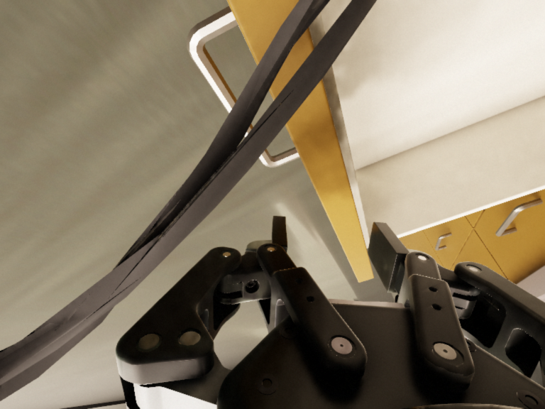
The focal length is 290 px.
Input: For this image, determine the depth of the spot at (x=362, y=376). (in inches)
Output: 2.8 in.
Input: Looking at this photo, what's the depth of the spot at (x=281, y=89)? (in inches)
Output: 4.0 in.
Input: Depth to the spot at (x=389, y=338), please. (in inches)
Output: 3.2 in.
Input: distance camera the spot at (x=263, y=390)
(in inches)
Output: 2.6 in.
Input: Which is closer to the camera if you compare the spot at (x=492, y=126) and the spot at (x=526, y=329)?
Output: The spot at (x=526, y=329).
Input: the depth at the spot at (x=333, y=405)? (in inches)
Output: 2.5 in.
